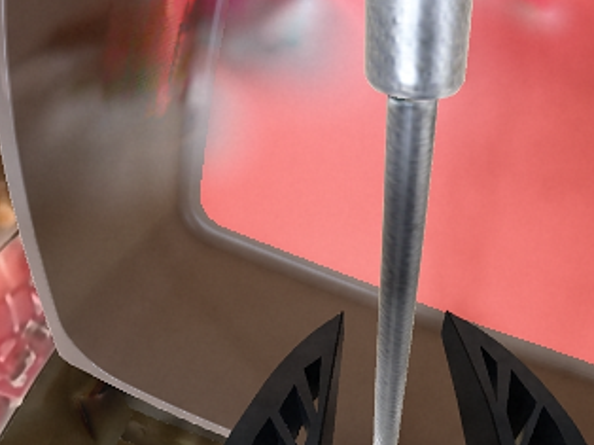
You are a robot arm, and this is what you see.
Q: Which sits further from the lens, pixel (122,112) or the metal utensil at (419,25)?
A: Pixel (122,112)
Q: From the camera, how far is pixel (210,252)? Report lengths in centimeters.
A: About 38.1cm
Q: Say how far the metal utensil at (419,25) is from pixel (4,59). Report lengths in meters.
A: About 0.163m
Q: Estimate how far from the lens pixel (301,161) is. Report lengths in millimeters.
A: About 322mm
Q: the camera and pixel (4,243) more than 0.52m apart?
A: No
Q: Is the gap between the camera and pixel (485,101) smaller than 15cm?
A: No
